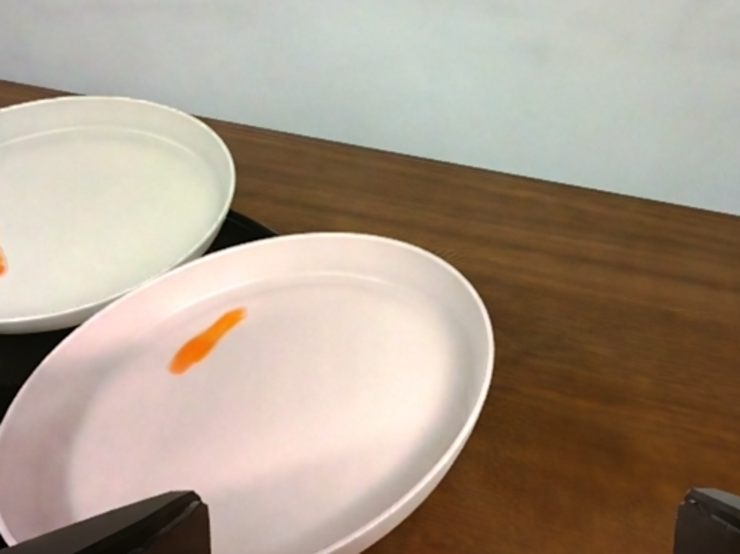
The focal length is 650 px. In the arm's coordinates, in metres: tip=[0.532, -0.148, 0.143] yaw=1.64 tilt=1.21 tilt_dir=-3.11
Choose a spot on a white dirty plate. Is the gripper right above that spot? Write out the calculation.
White dirty plate: pixel (57, 237)
Going straight down, the gripper lands: below the image
Offset right in the image: about -0.188 m
Offset up in the image: about 0.256 m
Image right, in the arm's axes = (cos(yaw), sin(yaw)) = (cos(1.64), sin(1.64)) = (-0.069, 0.998)
Image up, in the arm's axes = (-sin(yaw), cos(yaw)) = (-0.998, -0.069)
Move = offset right * image right + offset up * image up = -0.188 * (-0.069, 0.998) + 0.256 * (-0.998, -0.069) = (-0.243, -0.205) m
New position = tip + move = (0.532, -0.148) + (-0.243, -0.205) = (0.289, -0.353) m
Distance to move = sqrt((-0.243)^2 + (-0.205)^2) = 0.318 m
Lined up (within 0.02 m)? 0.318 >= 0.02, so no
